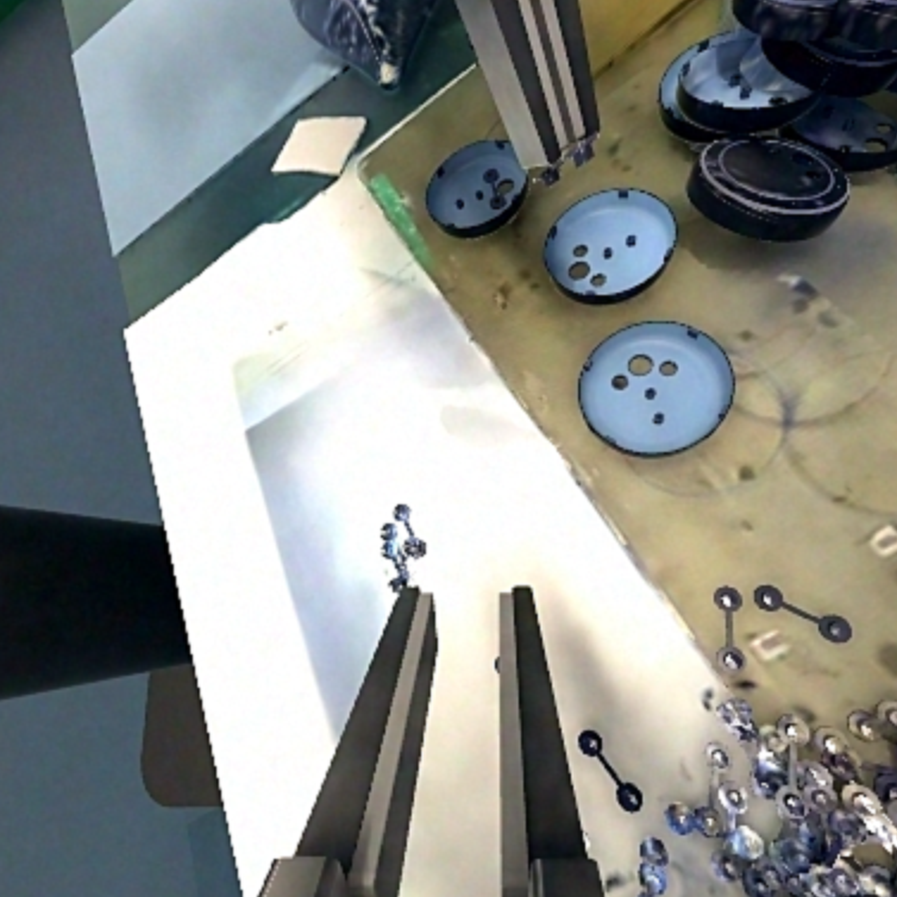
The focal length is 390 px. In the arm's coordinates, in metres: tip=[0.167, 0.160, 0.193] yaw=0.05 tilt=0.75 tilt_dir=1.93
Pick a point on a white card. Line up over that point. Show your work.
White card: at (320, 141)
Spot straight below the gripper: (539, 600)
Error right in the picture ≈ -0.169 m
Error up in the picture ≈ 0.354 m
Picture right, in the arm's axes = (cos(yaw), sin(yaw)) = (cos(0.05), sin(0.05)) = (0.999, 0.050)
Picture up, in the arm's axes = (-sin(yaw), cos(yaw)) = (-0.050, 0.999)
Move = error right · picture right + error up · picture up = -0.169 · (0.999, 0.050) + 0.354 · (-0.050, 0.999) = (-0.187, 0.345) m
New position = tip + move = (0.167, 0.160) + (-0.187, 0.345) = (-0.020, 0.505) m
Distance to move = √((-0.187)² + 0.345²) = 0.392 m
Lined up before moving (within 0.02 m)? 0.392 ≥ 0.02, so no
